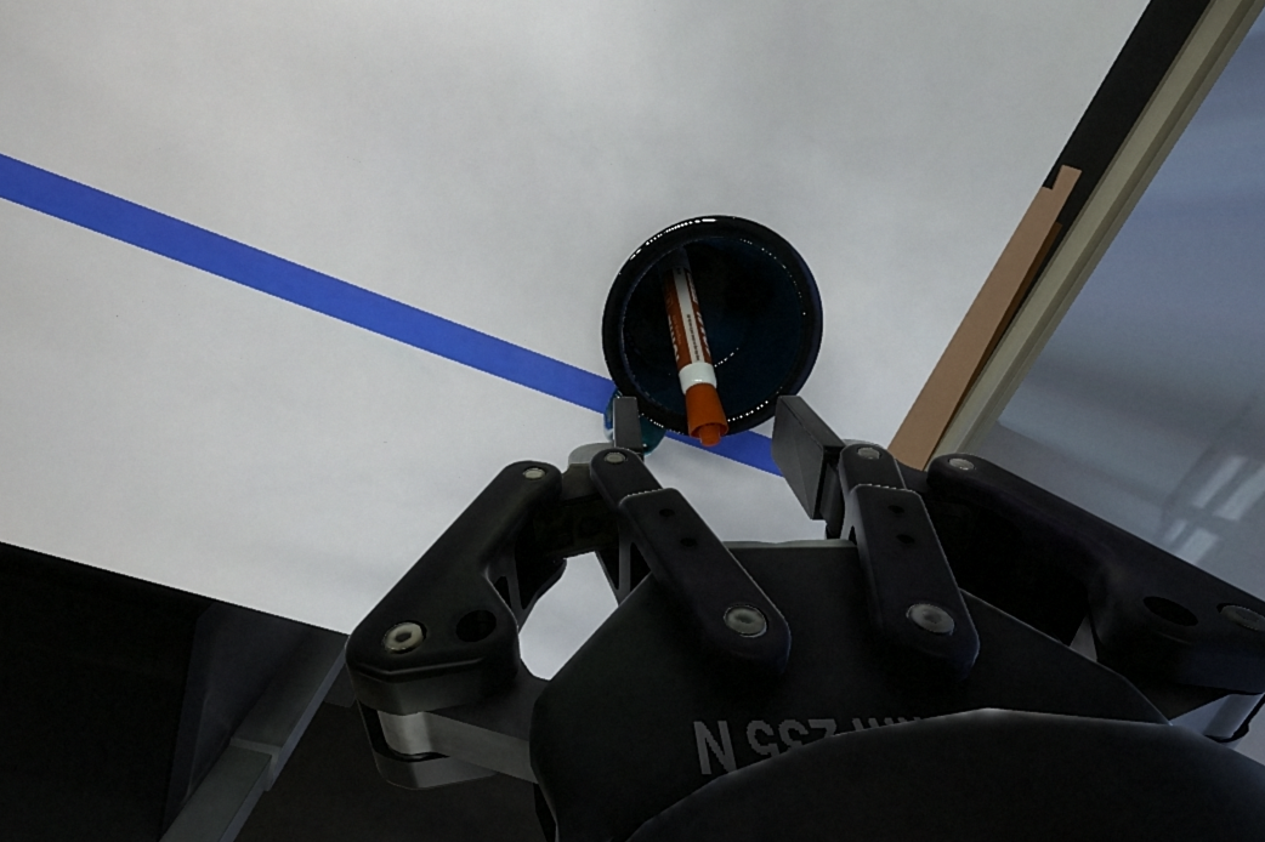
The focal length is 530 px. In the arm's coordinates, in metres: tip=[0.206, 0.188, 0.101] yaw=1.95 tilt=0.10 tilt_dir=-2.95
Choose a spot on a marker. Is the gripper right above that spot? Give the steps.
Marker: pixel (671, 280)
Where the gripper would land: (651, 334)
Error right in the image ≈ 0.008 m
Error up in the image ≈ 0.034 m
Image right, in the arm's axes = (cos(yaw), sin(yaw)) = (cos(1.95), sin(1.95)) = (-0.370, 0.929)
Image up, in the arm's axes = (-sin(yaw), cos(yaw)) = (-0.929, -0.370)
Move = error right * image right + error up * image up = 0.008 * (-0.370, 0.929) + 0.034 * (-0.929, -0.370) = (-0.035, -0.005) m
Goal = tip + move = (0.206, 0.188) + (-0.035, -0.005) = (0.171, 0.183) m
Length of the move = sqrt((-0.035)^2 + (-0.005)^2) = 0.035 m
Lined up (within 0.02 m)? 0.035 >= 0.02, so no
